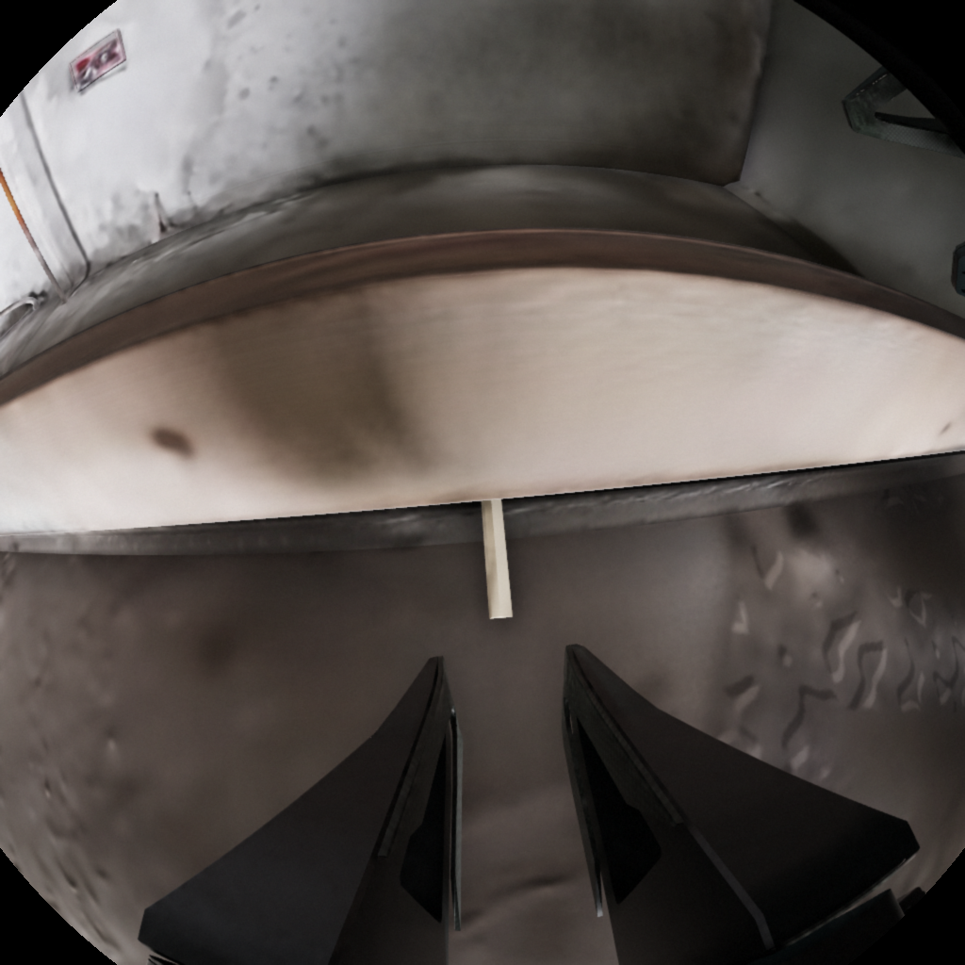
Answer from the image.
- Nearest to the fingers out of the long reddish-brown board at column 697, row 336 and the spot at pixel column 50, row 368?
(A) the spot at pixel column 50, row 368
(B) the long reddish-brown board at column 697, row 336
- B
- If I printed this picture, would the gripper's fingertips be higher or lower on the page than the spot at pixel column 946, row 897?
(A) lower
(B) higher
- B
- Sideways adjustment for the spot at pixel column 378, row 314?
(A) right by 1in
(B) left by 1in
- B
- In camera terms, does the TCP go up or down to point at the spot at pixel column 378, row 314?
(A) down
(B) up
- B
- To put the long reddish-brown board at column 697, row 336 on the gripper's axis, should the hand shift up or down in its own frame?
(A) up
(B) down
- A
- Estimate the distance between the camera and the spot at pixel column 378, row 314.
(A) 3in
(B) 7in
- A
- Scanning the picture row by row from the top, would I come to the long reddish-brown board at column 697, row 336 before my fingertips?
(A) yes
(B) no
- A
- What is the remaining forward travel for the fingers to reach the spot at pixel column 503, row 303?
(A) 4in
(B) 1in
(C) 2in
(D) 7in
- B
